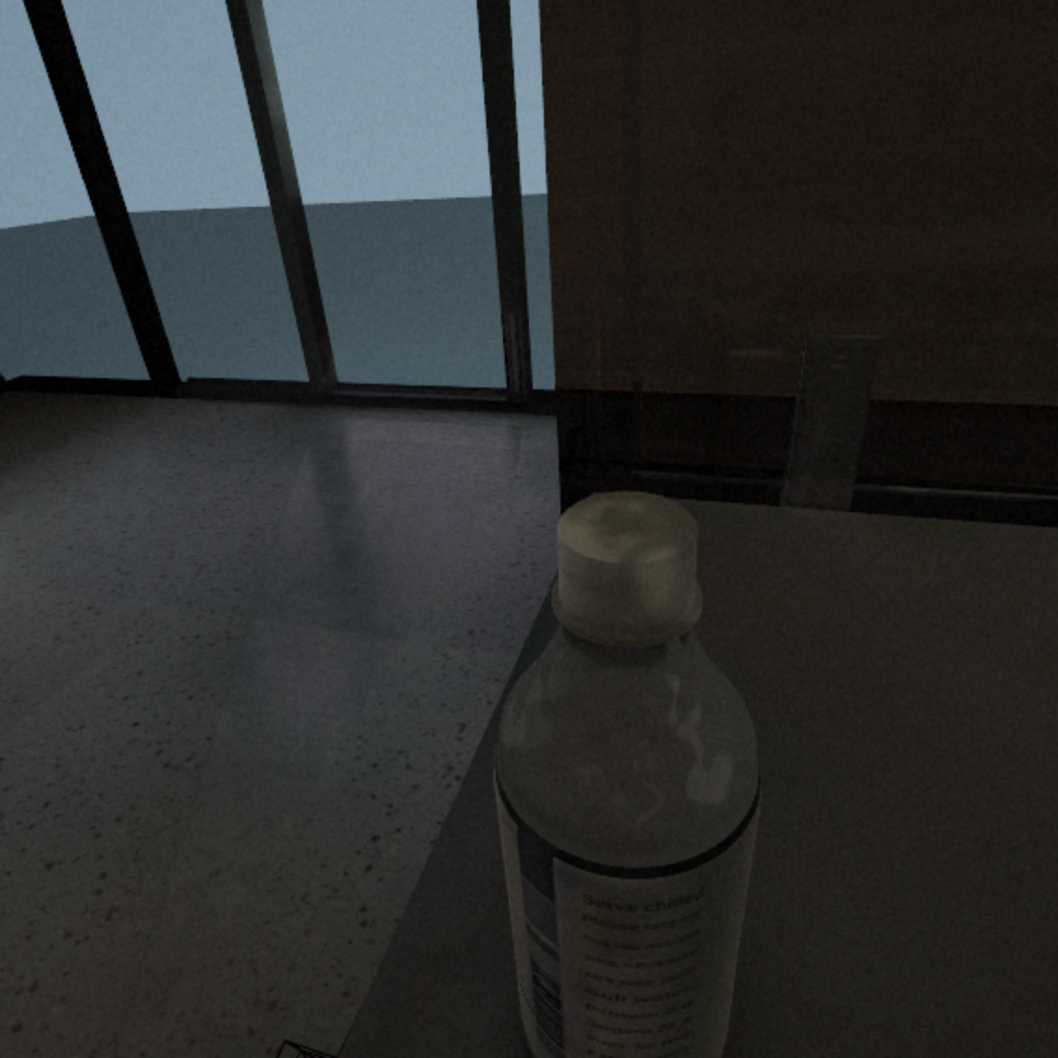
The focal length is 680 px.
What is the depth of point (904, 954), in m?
0.25
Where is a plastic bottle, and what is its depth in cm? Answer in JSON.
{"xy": [610, 859], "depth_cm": 14.3}
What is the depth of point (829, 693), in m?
0.36
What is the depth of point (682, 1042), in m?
0.18
